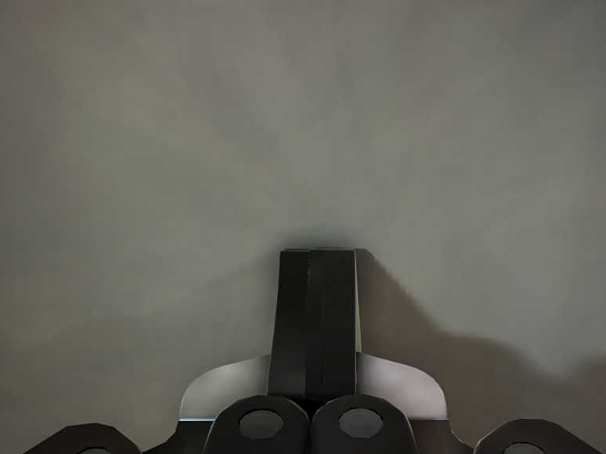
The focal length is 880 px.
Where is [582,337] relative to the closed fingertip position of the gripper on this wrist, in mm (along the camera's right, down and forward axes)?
(52, 9, 21)

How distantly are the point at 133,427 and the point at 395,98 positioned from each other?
0.257 ft

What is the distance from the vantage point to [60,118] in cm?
12.5

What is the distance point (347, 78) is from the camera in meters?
0.129

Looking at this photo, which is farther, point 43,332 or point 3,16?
point 43,332

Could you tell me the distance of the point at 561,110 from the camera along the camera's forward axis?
0.139 meters

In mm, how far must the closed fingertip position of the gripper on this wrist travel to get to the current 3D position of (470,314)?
31

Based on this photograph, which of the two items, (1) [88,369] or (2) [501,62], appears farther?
(1) [88,369]

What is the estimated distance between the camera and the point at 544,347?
17.1cm

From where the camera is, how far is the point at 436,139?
0.138m

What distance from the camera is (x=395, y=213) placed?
0.476 feet

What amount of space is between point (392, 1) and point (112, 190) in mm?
50

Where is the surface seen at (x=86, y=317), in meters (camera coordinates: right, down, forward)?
(-0.035, 0.015, 0.147)

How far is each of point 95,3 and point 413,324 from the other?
80mm

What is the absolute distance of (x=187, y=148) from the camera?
13.1 centimetres

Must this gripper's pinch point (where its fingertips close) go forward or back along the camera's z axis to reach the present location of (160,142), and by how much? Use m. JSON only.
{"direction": "back", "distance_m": 0.020}

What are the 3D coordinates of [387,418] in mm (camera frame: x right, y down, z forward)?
(10, 23, 105)

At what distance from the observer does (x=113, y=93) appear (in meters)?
0.124

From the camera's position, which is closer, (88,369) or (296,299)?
(296,299)

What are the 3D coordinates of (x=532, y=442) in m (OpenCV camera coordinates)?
(0.026, 0.025, 0.100)

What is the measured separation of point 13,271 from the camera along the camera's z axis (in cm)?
13.9

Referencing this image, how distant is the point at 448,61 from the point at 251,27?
3.0cm

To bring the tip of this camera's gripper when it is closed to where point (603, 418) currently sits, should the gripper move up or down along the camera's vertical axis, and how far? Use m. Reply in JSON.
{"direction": "down", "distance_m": 0.029}

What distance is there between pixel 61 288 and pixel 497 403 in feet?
0.294
